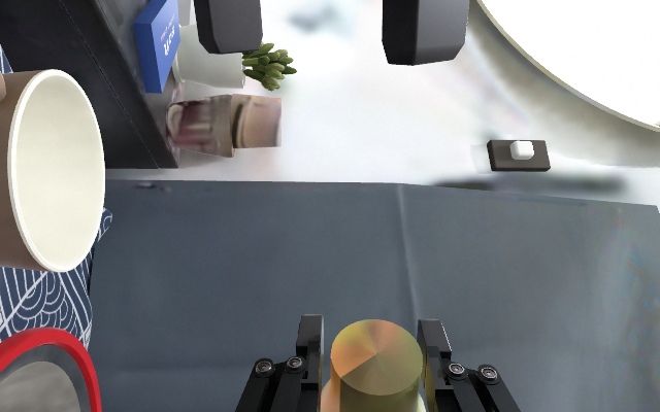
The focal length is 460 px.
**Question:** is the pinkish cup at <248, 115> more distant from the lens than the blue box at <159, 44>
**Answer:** yes

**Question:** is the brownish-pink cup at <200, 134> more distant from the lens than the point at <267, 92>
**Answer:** no

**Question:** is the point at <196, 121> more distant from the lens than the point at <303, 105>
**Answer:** no

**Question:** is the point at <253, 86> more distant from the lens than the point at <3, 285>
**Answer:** yes

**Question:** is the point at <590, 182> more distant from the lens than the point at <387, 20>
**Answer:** yes

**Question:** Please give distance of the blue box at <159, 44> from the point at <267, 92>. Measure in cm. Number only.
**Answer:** 19.7

